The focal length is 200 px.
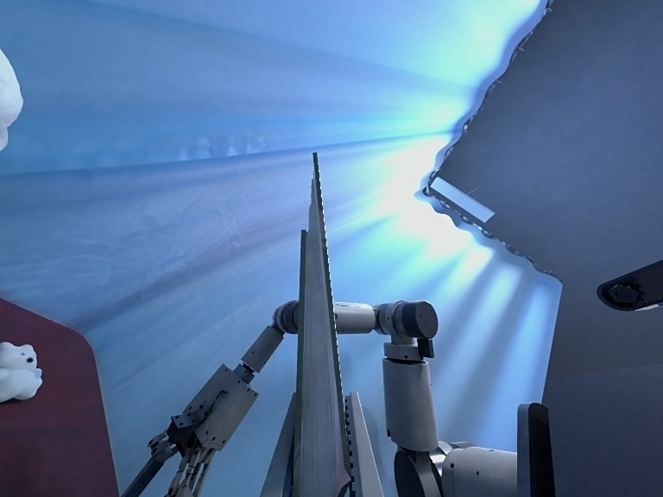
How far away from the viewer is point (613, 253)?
1128 mm

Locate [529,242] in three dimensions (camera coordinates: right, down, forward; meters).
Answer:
(1.403, -0.040, 1.382)

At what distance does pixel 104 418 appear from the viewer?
375 mm

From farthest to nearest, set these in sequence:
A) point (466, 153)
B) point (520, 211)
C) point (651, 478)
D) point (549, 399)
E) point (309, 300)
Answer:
point (466, 153)
point (520, 211)
point (549, 399)
point (651, 478)
point (309, 300)

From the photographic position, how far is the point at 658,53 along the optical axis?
83.9 centimetres

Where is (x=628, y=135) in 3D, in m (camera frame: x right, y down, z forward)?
(1.459, -0.554, 0.960)

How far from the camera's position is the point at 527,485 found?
0.683 ft

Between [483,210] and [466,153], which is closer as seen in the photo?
[483,210]

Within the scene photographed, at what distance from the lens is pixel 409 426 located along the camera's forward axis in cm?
36.0

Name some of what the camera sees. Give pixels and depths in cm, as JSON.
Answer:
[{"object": "photo album", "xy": [328, 438], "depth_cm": 8.0}]

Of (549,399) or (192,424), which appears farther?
(192,424)

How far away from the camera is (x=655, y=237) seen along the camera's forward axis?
3.311 ft

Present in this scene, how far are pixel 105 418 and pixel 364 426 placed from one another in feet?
1.938

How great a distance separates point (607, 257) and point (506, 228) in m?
0.488

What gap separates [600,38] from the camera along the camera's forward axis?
3.017 ft

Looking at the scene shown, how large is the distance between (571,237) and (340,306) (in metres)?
1.700

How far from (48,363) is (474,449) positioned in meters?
0.721

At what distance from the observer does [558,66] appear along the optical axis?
3.375 ft
